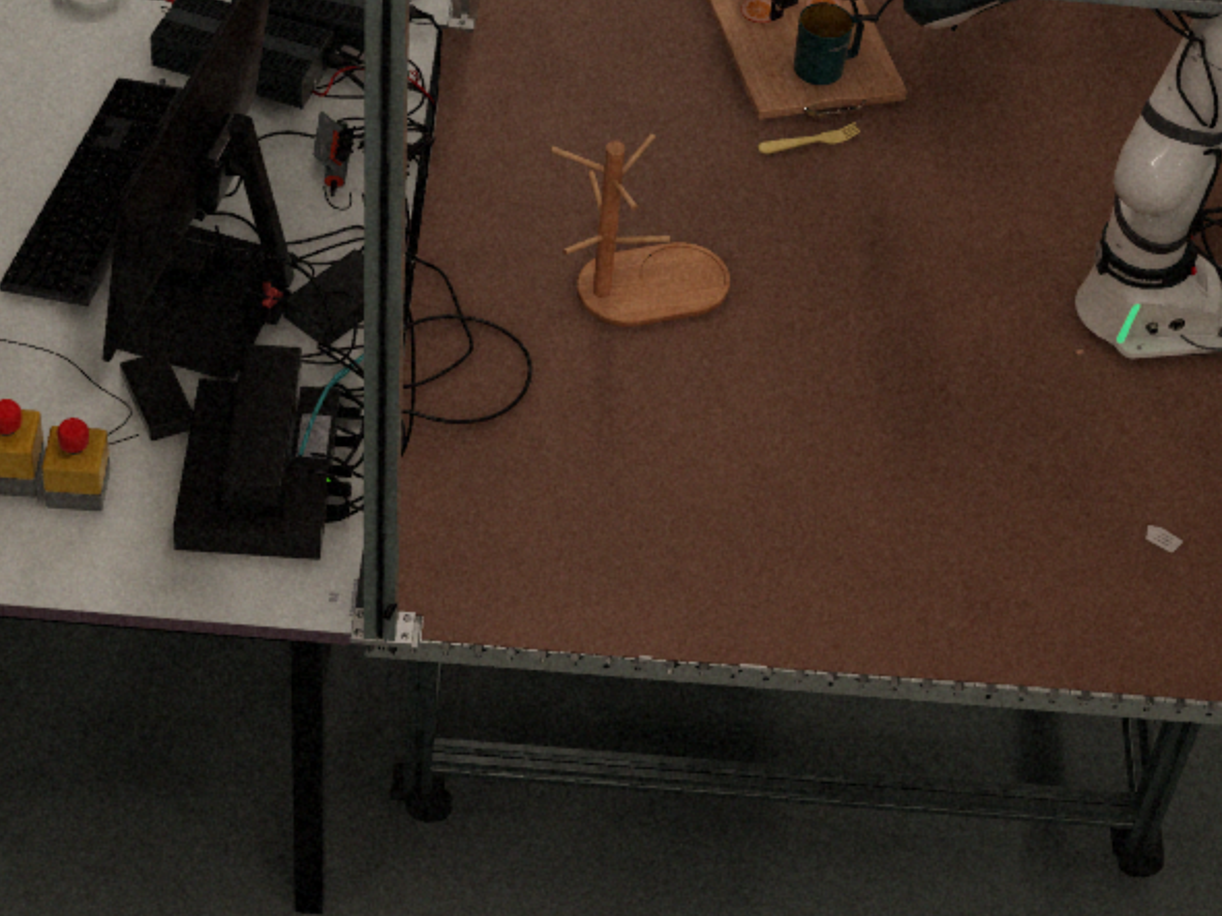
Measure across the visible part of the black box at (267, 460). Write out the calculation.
Actual span ≈ 28.3 cm
Opposite edges: (256, 556), (282, 345)
Span in the image = sqrt((282 - 256)^2 + (556 - 345)^2) = 213 px
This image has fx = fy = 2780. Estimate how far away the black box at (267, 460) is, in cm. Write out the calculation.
Distance = focal length * actual span / span in the image = 2780 * 28.3 / 213 = 369.4 cm
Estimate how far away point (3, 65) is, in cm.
410.5
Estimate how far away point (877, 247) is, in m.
3.997
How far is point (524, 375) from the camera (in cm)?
376.8
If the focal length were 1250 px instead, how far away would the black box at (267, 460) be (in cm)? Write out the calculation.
Distance = focal length * actual span / span in the image = 1250 * 28.3 / 213 = 166.1 cm
